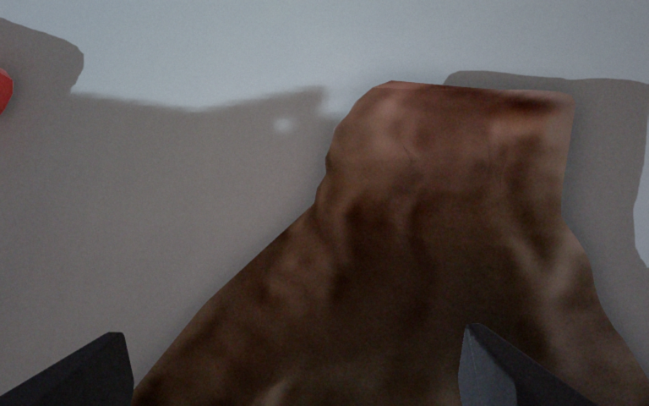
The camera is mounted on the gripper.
In this image, the depth of the point at (353,150) is roughly 163 millimeters.
In this image, the depth of the point at (473,157) is roughly 165 millimeters.
In this image, the depth of the point at (342,205) is roughly 163 millimeters.
In this image, the depth of the point at (469,312) is roughly 160 millimeters.
